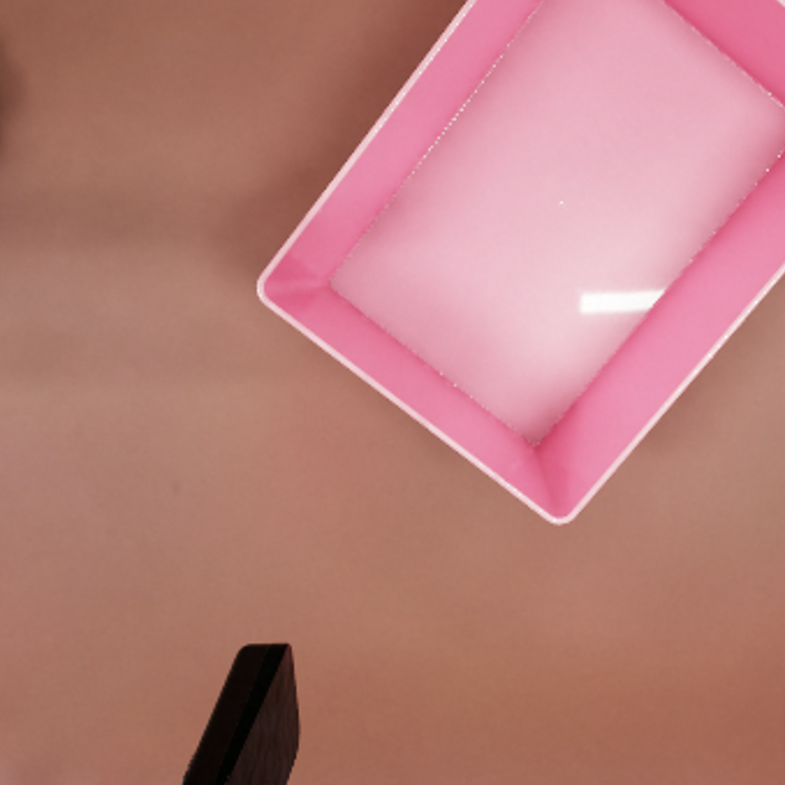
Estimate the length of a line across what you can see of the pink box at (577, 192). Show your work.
Physical size ≈ 24.7 cm
Endpoints: (422, 60), (736, 329)
Apparent size = √((736 − 422)² + (329 − 60)²) = 413 px
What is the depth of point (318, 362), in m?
0.567
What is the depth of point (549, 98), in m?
0.534
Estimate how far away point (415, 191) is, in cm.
54.3
